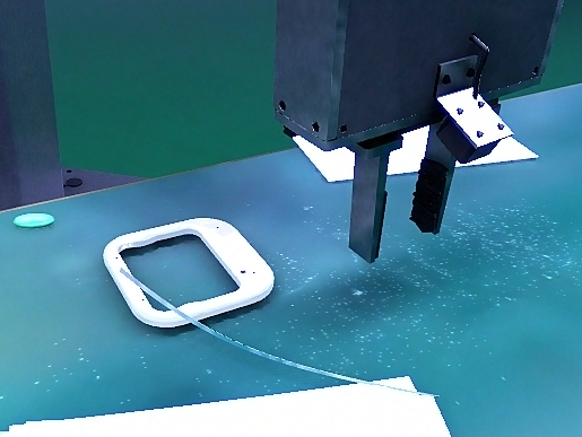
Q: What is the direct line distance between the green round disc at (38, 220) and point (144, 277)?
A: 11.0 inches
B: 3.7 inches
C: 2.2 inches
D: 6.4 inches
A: B
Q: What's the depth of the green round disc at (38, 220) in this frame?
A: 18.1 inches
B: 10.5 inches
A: A
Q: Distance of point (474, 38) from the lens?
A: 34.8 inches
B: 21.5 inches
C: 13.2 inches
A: C
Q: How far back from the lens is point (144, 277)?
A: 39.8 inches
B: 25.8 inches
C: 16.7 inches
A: C
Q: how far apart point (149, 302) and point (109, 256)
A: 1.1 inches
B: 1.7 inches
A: B
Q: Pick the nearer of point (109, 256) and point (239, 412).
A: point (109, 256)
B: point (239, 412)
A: B
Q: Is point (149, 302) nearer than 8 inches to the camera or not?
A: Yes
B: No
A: B
